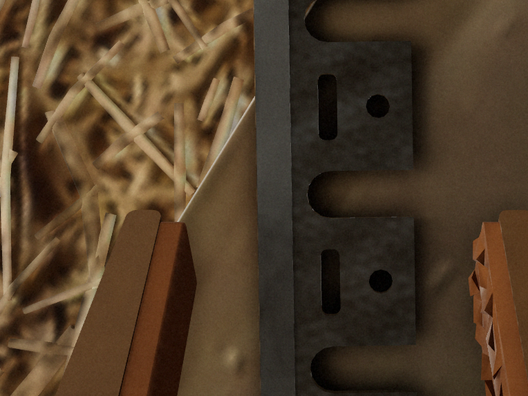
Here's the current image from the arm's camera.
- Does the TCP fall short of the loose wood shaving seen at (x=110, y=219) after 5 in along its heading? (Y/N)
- N.
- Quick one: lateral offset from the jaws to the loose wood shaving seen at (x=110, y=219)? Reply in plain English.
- Roughly 2.1 in left for the loose wood shaving seen at (x=110, y=219).
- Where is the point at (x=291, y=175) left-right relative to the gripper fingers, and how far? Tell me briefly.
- 0.3 in left.
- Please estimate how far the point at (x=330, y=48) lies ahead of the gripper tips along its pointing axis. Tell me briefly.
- Roughly 1.4 in ahead of the tips.
